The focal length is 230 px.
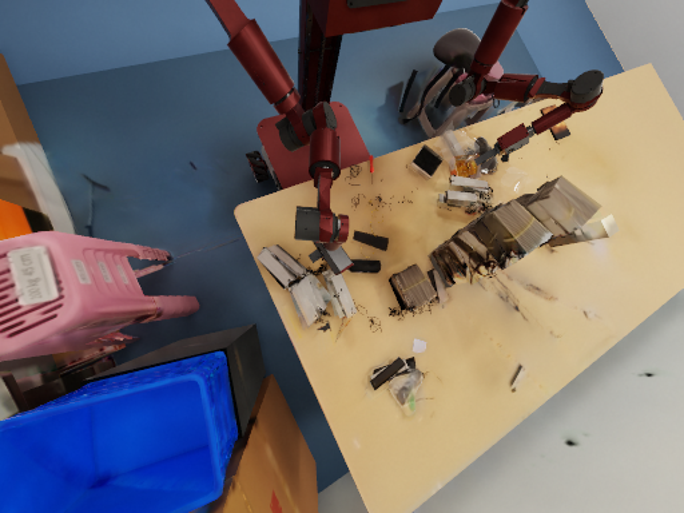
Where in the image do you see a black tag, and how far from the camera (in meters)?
[388, 376], 0.738 meters

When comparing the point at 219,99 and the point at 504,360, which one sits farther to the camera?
the point at 219,99

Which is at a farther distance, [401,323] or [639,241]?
[639,241]

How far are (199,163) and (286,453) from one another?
164.8cm

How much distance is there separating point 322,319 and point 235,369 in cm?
38.9

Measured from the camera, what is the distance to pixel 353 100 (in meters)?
1.762

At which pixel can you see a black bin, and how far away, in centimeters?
(242, 378), 87.7 centimeters

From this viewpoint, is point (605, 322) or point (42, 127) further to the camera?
point (42, 127)

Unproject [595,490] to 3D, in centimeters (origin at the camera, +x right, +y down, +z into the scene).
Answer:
(90.2, 83.5, 82.6)

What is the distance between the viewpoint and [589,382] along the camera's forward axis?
48.40 inches

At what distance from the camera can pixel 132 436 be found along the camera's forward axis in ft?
2.231

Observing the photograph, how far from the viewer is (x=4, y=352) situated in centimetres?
63.8

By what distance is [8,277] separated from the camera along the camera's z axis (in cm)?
65.9

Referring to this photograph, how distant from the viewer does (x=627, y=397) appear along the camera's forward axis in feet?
3.534

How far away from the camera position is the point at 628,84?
1.262 m

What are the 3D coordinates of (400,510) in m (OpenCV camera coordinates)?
(0.176, 0.770, 0.702)

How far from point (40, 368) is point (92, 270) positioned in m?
0.671

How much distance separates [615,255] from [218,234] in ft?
6.649

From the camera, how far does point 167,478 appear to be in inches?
24.03
